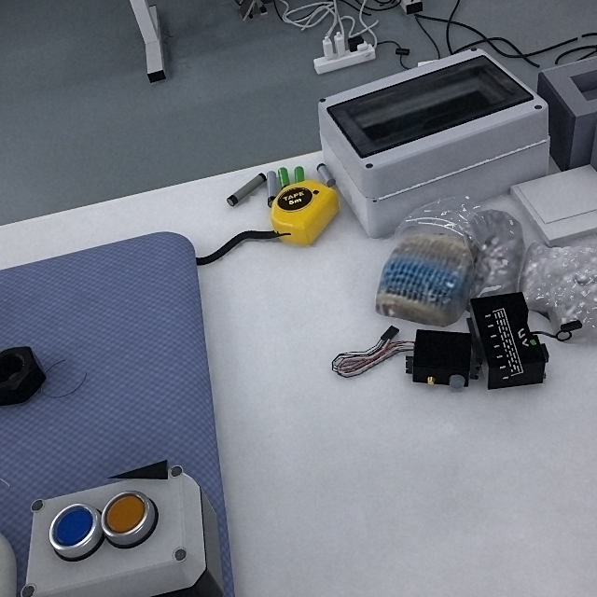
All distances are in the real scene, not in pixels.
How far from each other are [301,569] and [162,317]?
9.79 inches

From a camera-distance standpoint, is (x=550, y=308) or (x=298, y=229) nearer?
(x=550, y=308)

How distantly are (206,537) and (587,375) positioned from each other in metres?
0.305

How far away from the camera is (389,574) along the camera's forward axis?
44.3cm

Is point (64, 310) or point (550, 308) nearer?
point (550, 308)

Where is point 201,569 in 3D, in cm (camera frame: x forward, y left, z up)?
(39.3, 5.5, -15.5)

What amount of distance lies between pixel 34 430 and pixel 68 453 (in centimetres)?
4.3

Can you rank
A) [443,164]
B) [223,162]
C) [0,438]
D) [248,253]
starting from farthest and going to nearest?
[223,162], [248,253], [443,164], [0,438]

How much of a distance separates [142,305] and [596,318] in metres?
0.380

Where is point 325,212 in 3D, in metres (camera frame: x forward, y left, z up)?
(0.672, -0.026, 0.085)

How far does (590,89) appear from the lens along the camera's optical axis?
68.6 cm

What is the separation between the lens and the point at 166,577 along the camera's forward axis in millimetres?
382

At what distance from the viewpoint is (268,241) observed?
68.7 centimetres

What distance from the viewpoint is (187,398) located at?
53.4 cm

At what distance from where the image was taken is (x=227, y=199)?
0.731 metres

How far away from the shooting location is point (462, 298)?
570 millimetres

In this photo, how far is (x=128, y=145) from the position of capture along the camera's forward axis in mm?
2225

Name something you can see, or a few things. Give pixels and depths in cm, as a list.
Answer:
- black electronic module [493, 329]: 52.4 cm
- white square block [573, 209]: 62.5 cm
- black servo motor [443, 357]: 52.2 cm
- yellow tape measure [318, 207]: 66.4 cm
- electrical box [442, 136]: 61.9 cm
